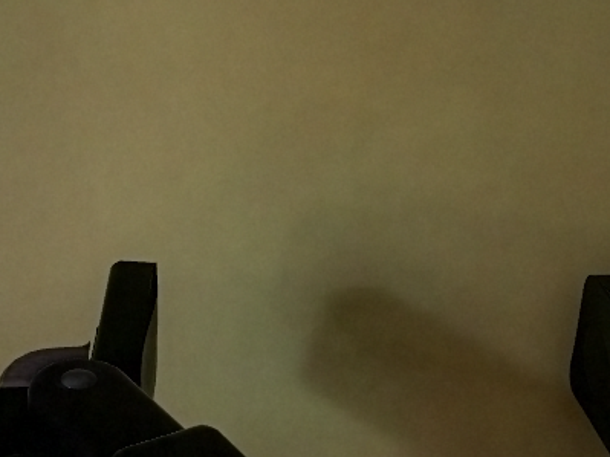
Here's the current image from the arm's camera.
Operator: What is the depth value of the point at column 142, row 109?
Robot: 20.1 centimetres
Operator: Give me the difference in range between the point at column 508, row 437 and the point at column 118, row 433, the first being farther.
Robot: 7.1 centimetres
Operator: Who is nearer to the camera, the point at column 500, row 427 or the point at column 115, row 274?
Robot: the point at column 115, row 274
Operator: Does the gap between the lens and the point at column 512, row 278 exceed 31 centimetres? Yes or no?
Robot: no
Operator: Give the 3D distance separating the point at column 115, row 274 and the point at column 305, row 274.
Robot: 4.8 centimetres
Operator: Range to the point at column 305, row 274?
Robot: 19.0 centimetres
